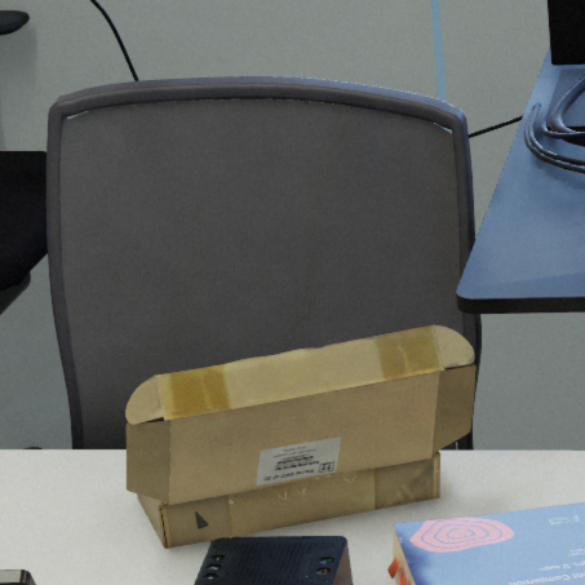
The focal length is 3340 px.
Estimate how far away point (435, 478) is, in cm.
303.1
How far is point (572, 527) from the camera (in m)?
2.86
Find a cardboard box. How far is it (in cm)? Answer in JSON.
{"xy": [359, 447], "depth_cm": 297.7}
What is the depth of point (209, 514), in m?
2.99
